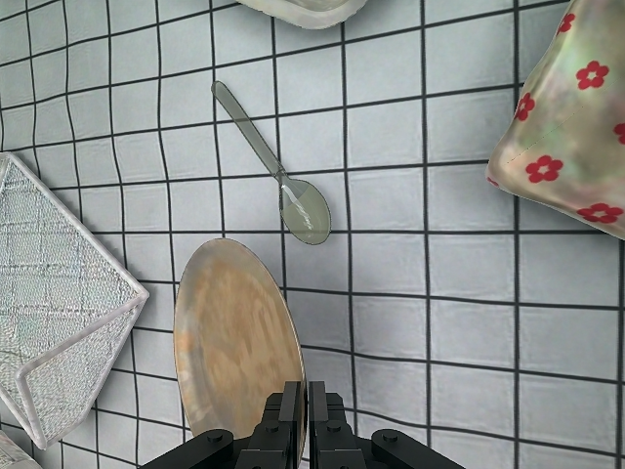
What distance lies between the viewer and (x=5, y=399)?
14.69 inches

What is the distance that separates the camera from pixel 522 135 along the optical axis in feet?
0.67

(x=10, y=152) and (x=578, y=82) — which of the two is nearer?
(x=578, y=82)

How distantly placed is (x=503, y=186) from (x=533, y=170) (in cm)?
1.6

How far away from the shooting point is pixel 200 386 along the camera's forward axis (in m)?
0.29

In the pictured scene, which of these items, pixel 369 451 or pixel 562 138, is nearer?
pixel 369 451

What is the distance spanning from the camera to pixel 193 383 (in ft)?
0.95

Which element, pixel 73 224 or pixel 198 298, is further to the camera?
pixel 73 224

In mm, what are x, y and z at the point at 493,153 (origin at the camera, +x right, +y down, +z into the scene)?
(84, -37, 211)

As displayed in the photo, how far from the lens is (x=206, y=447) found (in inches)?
5.58

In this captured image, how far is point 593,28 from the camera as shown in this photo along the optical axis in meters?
0.19

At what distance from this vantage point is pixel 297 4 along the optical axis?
0.26 m

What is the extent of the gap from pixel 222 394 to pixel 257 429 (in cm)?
12.5

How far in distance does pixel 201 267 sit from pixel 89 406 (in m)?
0.20

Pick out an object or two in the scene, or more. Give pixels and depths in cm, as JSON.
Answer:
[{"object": "translucent spoon", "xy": [312, 208], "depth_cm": 28.7}]

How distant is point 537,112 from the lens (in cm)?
20.2

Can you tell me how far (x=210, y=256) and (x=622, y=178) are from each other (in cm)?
20.5

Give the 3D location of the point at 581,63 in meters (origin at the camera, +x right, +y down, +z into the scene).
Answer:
(0.114, -0.073, 0.193)
